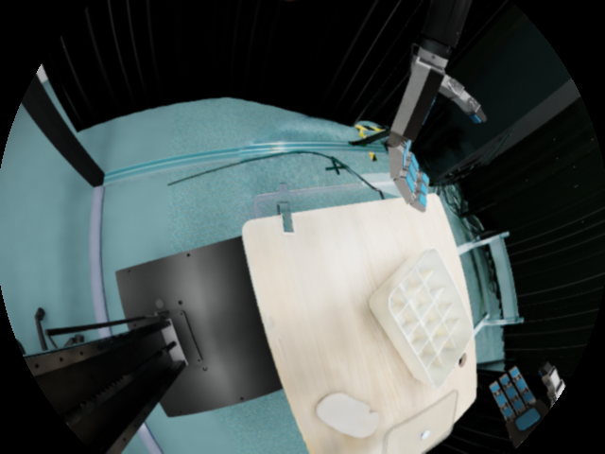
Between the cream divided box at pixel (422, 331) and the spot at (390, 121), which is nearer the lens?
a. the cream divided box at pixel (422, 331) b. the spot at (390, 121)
a.
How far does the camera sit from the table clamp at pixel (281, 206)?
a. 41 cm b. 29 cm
a.
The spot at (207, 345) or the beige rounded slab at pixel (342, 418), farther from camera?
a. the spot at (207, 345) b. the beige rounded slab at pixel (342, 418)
a.
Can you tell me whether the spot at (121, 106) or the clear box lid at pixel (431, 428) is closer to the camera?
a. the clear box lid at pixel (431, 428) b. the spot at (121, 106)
a.
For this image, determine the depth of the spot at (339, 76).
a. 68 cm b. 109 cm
b.
